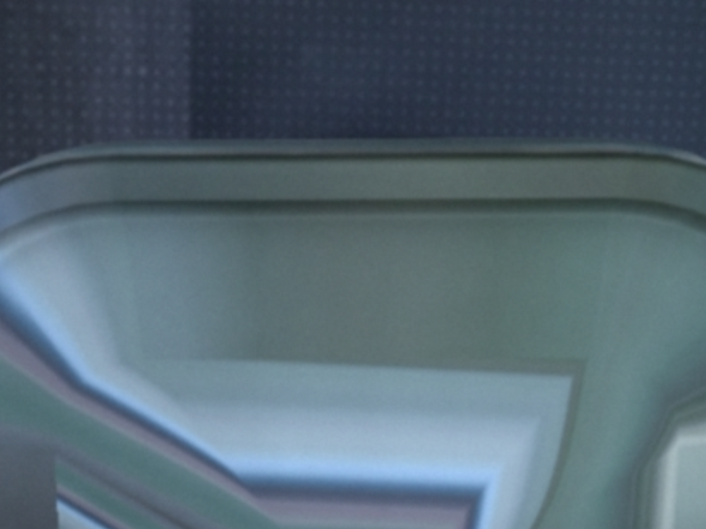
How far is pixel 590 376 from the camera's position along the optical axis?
118 mm

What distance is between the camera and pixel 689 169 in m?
0.113

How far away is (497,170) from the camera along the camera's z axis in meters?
0.113

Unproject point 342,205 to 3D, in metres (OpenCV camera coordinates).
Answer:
(-0.001, -0.005, 0.114)

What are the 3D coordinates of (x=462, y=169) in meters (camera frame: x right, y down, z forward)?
(0.010, -0.008, 0.113)

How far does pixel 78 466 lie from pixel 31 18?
0.384ft

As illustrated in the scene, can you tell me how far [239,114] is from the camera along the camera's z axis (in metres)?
0.217

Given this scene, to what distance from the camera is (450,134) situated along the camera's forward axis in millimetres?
217

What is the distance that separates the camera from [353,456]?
0.390ft

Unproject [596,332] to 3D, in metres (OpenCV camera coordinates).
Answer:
(0.023, 0.006, 0.117)

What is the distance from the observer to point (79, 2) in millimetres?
215

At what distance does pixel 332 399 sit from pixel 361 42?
0.110 meters

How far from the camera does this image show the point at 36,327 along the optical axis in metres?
0.117

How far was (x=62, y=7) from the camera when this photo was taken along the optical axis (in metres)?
0.215

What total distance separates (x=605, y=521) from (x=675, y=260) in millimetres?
26
